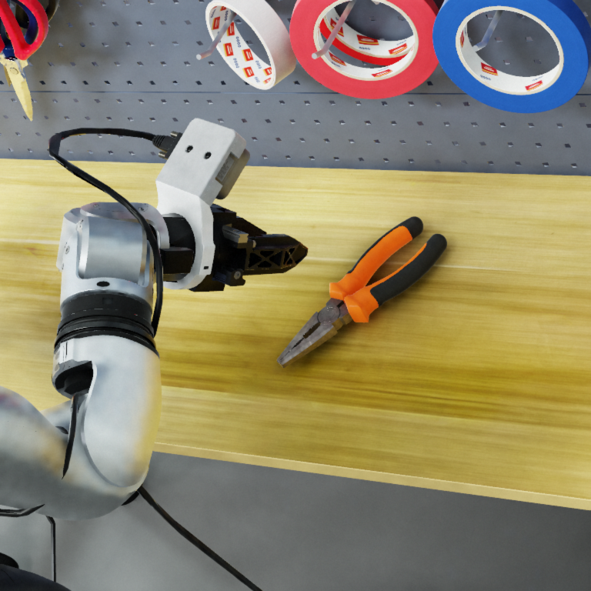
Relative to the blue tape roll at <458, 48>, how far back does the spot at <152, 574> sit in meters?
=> 0.90m
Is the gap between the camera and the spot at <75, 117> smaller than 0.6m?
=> No
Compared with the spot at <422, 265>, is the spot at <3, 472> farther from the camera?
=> No
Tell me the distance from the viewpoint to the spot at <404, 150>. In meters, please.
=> 1.35m
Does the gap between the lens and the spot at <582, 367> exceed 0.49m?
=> Yes
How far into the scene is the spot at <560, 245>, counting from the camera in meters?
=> 1.25m
